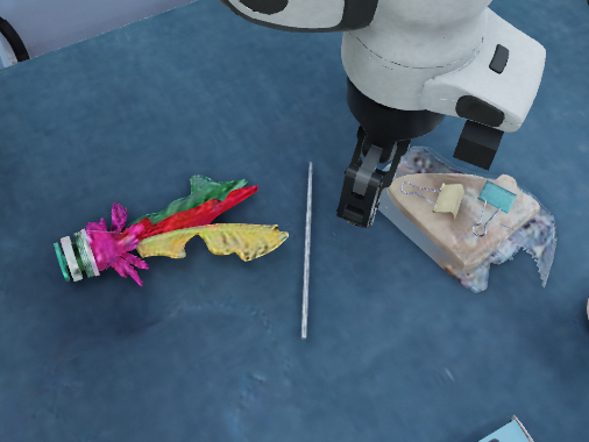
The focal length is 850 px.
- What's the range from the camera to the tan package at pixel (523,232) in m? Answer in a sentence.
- From the lens, the tan package at pixel (523,232) is about 0.766m away.
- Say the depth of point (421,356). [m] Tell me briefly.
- The depth of point (421,356) is 0.730m.
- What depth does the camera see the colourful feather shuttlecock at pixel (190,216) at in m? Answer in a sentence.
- From the lens, the colourful feather shuttlecock at pixel (190,216) is about 0.763m away.
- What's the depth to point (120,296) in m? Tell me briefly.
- The camera depth at point (120,296) is 0.751m.
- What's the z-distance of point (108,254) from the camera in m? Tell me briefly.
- Point (108,254) lies at roughly 0.737m from the camera.
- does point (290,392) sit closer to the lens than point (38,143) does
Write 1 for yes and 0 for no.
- 1
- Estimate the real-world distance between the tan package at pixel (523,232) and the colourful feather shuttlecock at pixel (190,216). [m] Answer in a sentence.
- The direct distance between the tan package at pixel (523,232) and the colourful feather shuttlecock at pixel (190,216) works out to 0.300m.
